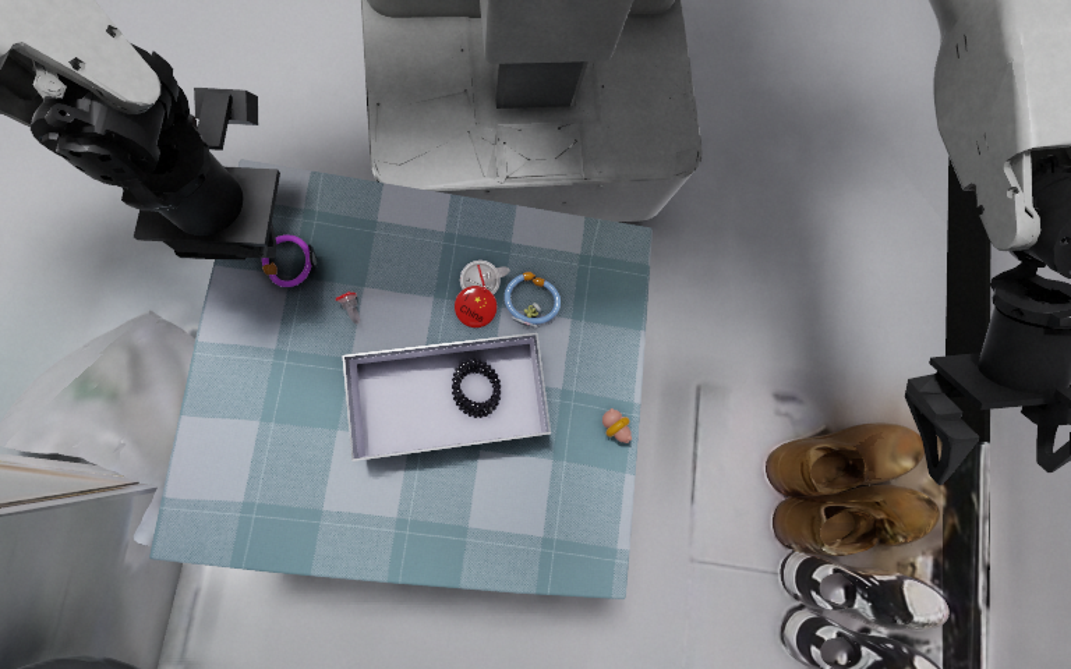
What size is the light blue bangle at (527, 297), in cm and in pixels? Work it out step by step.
True size: about 5.9 cm
Opposite edges: (511, 281), (550, 320)
Size in pixels = sqrt((550 - 511)^2 + (320 - 281)^2) = 55 px
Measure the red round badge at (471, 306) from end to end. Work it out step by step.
True size: about 4.4 cm
Opposite edges: (454, 306), (496, 306)
Size in pixels = 496 - 454 = 42 px
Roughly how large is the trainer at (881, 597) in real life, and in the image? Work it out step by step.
True size: about 29.1 cm
Opposite edges: (779, 572), (949, 614)
Size in pixels = sqrt((949 - 779)^2 + (614 - 572)^2) = 175 px
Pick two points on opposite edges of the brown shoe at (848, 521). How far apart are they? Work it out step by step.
True size: about 30.3 cm
Opposite edges: (774, 532), (939, 508)
Size in pixels = sqrt((939 - 774)^2 + (532 - 508)^2) = 167 px
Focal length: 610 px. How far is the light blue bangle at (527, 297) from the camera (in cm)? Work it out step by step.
Depth = focal length * true size / size in pixels = 610 * 5.9 / 55 = 65.4 cm
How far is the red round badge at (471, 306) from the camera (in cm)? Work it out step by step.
Depth = focal length * true size / size in pixels = 610 * 4.4 / 42 = 63.9 cm
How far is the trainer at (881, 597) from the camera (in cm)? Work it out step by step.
Depth = focal length * true size / size in pixels = 610 * 29.1 / 175 = 101.4 cm
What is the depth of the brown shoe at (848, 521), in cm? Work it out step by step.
Depth = focal length * true size / size in pixels = 610 * 30.3 / 167 = 110.7 cm
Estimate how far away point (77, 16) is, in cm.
32.0
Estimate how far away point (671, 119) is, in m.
0.934
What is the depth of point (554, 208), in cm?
99.6
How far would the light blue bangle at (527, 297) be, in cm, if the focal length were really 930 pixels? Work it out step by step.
Depth = focal length * true size / size in pixels = 930 * 5.9 / 55 = 99.8 cm
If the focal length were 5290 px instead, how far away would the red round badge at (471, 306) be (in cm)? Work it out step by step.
Depth = focal length * true size / size in pixels = 5290 * 4.4 / 42 = 554.2 cm
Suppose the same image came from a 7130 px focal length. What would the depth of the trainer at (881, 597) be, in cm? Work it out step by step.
Depth = focal length * true size / size in pixels = 7130 * 29.1 / 175 = 1185.6 cm
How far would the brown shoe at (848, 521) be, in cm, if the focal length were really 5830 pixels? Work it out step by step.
Depth = focal length * true size / size in pixels = 5830 * 30.3 / 167 = 1057.8 cm
